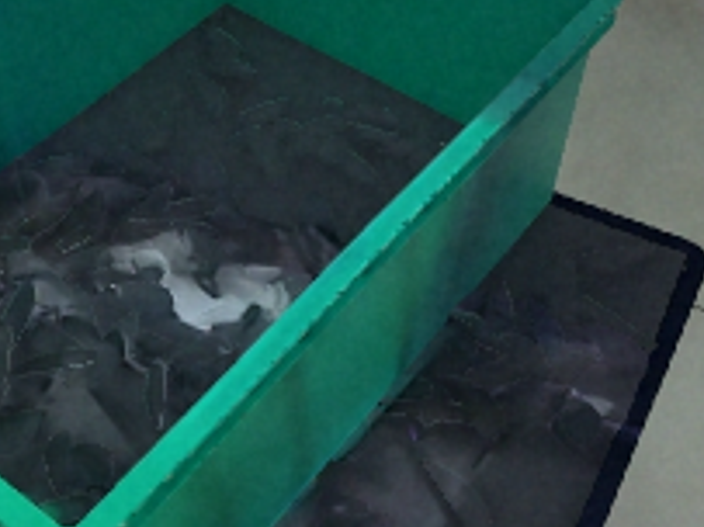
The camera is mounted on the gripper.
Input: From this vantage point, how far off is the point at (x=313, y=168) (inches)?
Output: 38.0
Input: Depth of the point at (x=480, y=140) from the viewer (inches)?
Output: 28.3
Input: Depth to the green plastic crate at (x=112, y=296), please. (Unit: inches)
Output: 34.0
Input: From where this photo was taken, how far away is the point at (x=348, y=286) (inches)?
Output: 25.8
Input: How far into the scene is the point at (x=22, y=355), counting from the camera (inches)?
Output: 32.7
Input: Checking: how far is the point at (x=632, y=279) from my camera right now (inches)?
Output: 37.2
